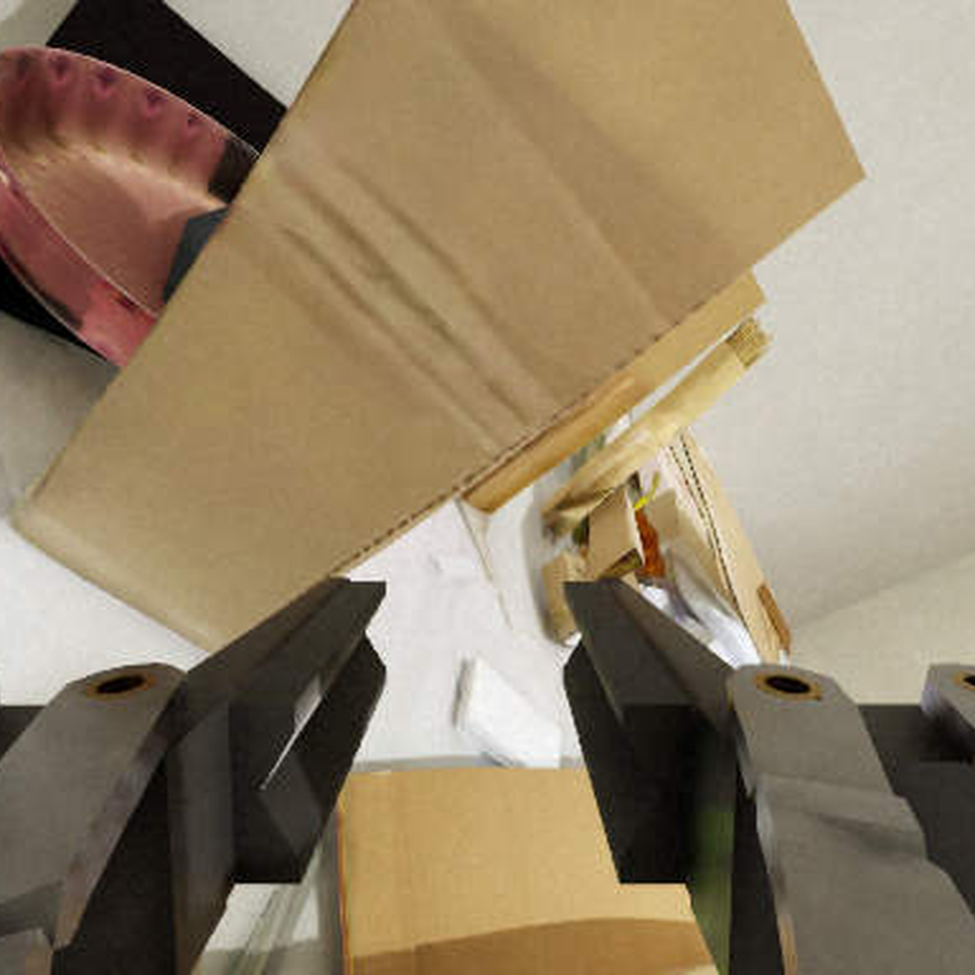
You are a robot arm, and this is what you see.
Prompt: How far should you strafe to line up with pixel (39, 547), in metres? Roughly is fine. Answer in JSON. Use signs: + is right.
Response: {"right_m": -0.18}

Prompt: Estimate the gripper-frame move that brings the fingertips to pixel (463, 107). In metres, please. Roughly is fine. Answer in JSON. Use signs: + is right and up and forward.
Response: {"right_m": 0.00, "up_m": 0.11, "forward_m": 0.02}

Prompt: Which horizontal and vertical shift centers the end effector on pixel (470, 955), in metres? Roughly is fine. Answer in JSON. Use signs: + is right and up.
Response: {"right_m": -0.01, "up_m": -0.20}

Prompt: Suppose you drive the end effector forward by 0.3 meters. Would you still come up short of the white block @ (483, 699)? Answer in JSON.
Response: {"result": false}

